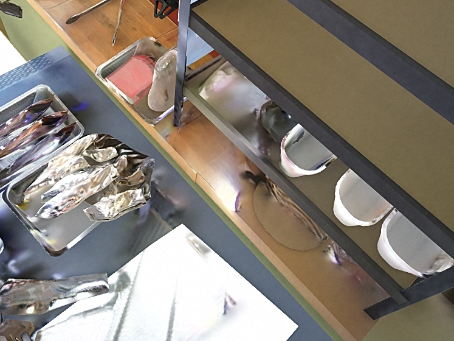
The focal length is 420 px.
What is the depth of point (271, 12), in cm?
113.4
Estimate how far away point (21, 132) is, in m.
1.539
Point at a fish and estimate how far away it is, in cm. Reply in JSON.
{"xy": [23, 140], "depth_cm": 152.5}
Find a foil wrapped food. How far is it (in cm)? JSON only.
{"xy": [132, 201], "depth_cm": 134.4}
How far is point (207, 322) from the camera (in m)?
1.267
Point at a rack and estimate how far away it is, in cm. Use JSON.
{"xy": [391, 89], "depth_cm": 102.0}
